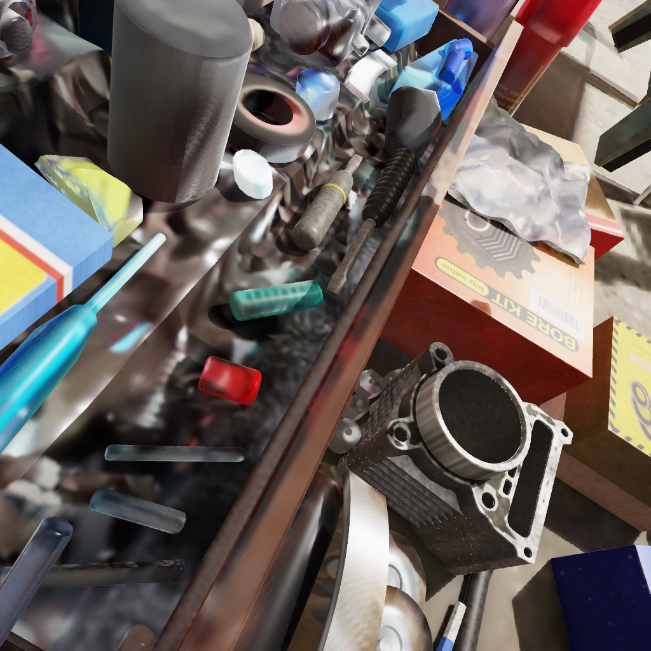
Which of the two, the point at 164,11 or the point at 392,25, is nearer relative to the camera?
the point at 164,11

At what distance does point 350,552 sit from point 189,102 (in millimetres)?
234

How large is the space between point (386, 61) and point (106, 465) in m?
0.405

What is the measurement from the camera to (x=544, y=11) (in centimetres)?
50.1

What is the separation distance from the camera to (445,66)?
44.1cm

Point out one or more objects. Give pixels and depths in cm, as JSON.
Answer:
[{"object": "teal screwdriver", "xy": [58, 351], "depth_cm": 18.7}, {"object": "grey engine cylinder block", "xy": [477, 511], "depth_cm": 28.3}, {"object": "small white stopper", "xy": [254, 175], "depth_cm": 28.5}, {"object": "dark grey cylinder", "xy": [177, 124], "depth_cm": 22.3}]

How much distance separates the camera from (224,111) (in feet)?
0.759

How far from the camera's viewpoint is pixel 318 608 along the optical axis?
0.258 meters

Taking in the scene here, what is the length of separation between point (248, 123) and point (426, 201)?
121mm

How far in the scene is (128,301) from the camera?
233 millimetres

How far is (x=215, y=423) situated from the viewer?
234mm

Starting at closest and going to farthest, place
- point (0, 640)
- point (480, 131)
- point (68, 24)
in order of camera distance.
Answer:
point (0, 640), point (68, 24), point (480, 131)

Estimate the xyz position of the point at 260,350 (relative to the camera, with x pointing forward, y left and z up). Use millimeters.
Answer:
(262, 35, -14)

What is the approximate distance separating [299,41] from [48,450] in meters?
0.333

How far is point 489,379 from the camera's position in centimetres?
31.6

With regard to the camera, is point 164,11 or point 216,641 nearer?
point 216,641

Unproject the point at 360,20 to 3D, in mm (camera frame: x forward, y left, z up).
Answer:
(383, -27, 240)

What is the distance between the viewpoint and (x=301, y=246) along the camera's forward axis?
304 mm
